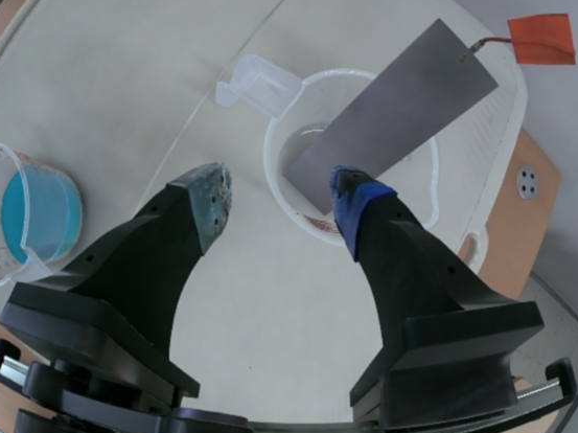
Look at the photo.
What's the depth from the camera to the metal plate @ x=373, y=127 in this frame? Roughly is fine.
16 centimetres

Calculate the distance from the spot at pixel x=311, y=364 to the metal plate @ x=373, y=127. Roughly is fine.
19 centimetres

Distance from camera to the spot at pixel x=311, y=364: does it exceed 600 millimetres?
No

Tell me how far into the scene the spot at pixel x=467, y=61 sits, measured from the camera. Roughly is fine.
11 centimetres

